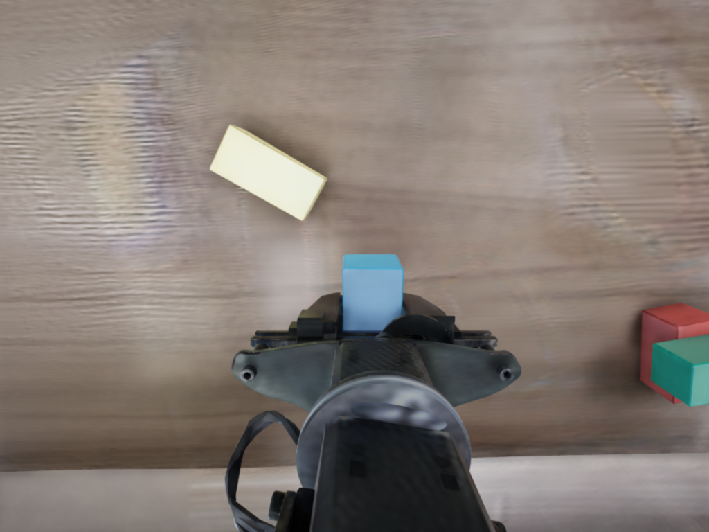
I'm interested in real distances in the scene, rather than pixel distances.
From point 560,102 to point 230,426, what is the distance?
13.05 inches

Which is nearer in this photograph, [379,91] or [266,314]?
[379,91]

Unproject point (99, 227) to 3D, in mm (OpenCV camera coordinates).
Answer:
(-173, -26, 235)

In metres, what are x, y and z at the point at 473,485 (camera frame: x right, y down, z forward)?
(0.021, 0.039, 0.062)

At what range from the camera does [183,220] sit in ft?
0.772

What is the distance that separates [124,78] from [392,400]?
0.248m

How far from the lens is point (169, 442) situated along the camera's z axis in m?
0.281

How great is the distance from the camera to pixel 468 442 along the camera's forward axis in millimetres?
77

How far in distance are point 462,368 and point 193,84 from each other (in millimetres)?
222

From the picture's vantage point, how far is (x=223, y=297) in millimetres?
250

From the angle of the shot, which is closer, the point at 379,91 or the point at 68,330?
the point at 379,91

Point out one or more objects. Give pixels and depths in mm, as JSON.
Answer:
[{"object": "yellow cuboid", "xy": [237, 154], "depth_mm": 198}]

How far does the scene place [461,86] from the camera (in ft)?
0.712

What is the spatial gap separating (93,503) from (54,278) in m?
0.186

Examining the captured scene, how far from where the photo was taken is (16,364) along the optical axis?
0.854ft

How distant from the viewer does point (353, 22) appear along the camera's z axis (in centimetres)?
20.7

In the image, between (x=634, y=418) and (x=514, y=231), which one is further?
(x=634, y=418)

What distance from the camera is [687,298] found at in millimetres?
257
